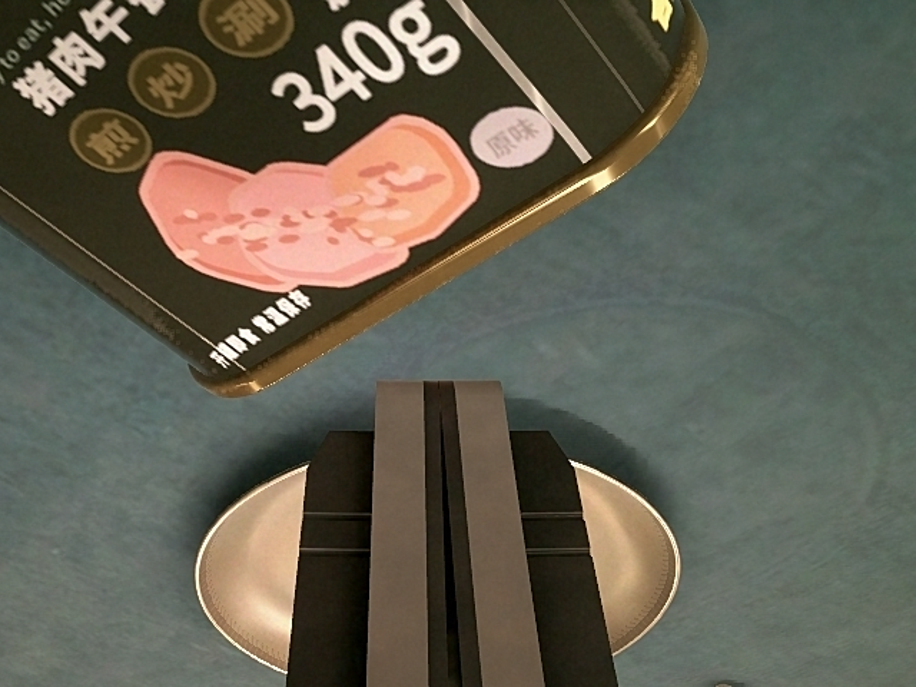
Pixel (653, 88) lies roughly 56 millimeters from the fingertips.
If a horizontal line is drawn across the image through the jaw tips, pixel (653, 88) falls above it.
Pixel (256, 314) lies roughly 46 millimeters from the fingertips.
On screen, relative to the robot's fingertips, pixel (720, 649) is lower.
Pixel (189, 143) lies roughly 52 millimeters from the fingertips.
